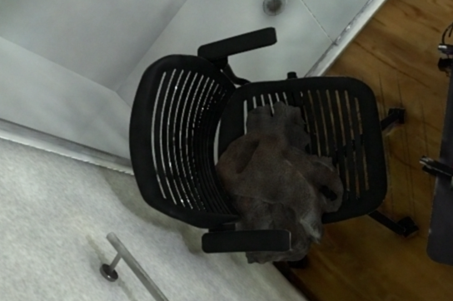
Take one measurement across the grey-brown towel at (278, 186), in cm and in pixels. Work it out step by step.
True size ≈ 23.5 cm
Edge pixels: (231, 202), (311, 176)
Size in the image = √((311 − 231)² + (202 − 176)²) = 84 px
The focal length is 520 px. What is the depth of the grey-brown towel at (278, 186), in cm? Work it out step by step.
Depth = focal length × true size / size in the image = 520 × 23.5 / 84 = 145.5 cm
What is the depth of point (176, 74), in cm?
139.2
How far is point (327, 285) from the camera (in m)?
1.810
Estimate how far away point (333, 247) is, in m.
1.832
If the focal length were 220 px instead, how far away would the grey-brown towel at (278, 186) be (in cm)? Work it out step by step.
Depth = focal length × true size / size in the image = 220 × 23.5 / 84 = 61.5 cm
